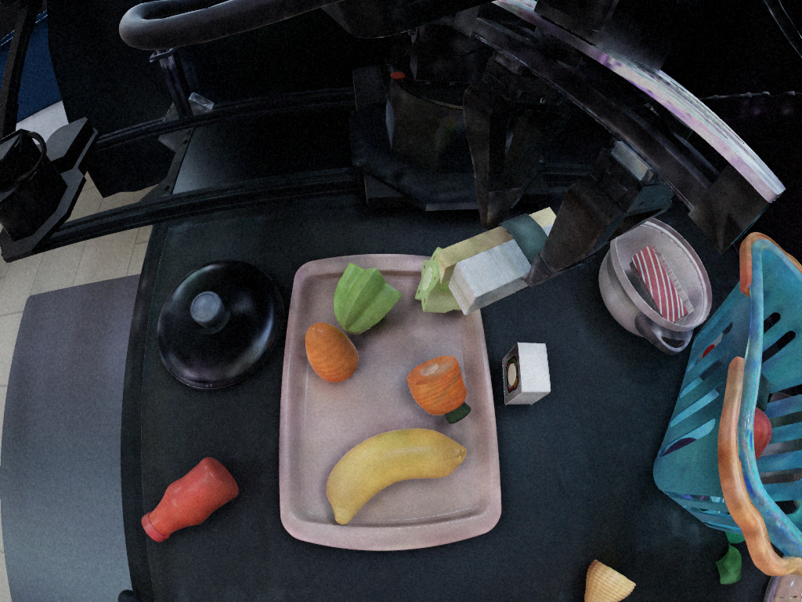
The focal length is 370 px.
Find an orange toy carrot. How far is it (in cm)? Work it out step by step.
Pixel: (428, 384)
Edges: (415, 400), (464, 383)
Apparent size = √((464 - 415)² + (400 - 383)²) = 52 px
Real size ≈ 3.5 cm
Depth = focal length × real size / apparent size = 370 × 3.5 / 52 = 24.9 cm
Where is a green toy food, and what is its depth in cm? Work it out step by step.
Pixel: (356, 295)
Edges: (336, 320), (381, 275)
Apparent size = √((381 - 336)² + (320 - 275)²) = 64 px
Real size ≈ 4.6 cm
Depth = focal length × real size / apparent size = 370 × 4.6 / 64 = 26.6 cm
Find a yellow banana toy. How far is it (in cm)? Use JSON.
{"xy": [352, 491], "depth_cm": 19.9}
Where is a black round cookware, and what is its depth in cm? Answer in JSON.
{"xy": [233, 318], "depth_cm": 26.4}
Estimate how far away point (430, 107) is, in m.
0.276
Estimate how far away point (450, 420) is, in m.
0.235
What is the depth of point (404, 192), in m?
0.315
